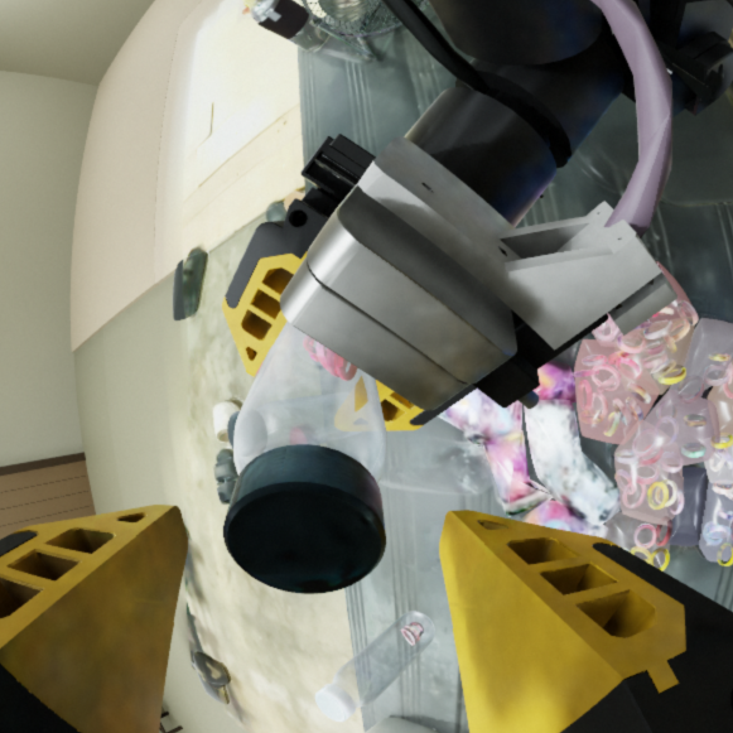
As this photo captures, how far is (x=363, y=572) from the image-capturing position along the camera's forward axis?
81mm

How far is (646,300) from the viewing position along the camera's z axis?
0.063 m

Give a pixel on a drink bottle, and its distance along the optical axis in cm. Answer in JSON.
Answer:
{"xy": [284, 11], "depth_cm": 35.1}

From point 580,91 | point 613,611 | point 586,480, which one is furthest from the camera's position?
point 586,480

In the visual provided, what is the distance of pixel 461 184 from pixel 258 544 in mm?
97

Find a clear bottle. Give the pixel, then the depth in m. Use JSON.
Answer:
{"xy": [362, 669], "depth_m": 0.273}

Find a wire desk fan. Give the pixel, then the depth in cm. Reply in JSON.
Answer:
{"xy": [338, 0], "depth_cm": 29.1}

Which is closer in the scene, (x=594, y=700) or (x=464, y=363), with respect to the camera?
(x=594, y=700)

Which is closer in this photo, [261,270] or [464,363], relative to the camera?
[464,363]

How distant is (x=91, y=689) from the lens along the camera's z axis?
0.035m

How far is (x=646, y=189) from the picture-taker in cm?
5.5

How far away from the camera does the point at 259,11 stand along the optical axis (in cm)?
34.1

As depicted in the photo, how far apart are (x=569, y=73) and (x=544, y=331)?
111mm

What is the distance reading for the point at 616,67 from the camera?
0.338 ft

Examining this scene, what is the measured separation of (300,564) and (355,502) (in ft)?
0.072

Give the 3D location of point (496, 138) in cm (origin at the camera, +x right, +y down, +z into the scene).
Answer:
(4.4, -7.8, 11.4)

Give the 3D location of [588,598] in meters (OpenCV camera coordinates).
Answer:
(0.032, 0.032, 0.043)

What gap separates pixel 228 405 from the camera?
118.3 cm

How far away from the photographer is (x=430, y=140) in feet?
0.399

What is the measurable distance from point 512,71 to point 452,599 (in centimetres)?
16.5
